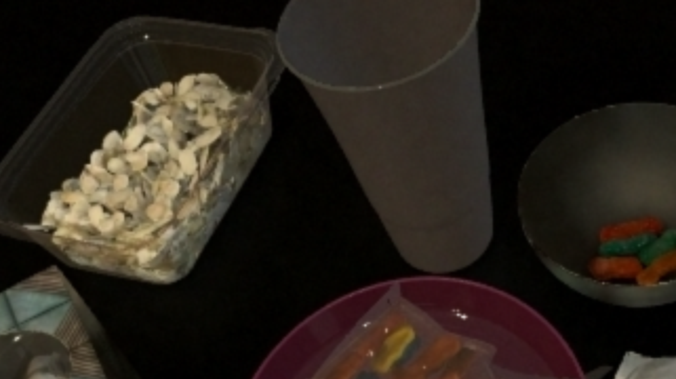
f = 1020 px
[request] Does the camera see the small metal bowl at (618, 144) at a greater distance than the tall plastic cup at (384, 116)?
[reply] yes
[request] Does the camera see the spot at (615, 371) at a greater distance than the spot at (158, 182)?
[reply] no
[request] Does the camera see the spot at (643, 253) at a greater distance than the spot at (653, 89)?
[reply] no
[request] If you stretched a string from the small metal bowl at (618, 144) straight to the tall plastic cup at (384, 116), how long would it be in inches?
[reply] approximately 7 inches
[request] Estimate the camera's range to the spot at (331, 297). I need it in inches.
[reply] approximately 24 inches
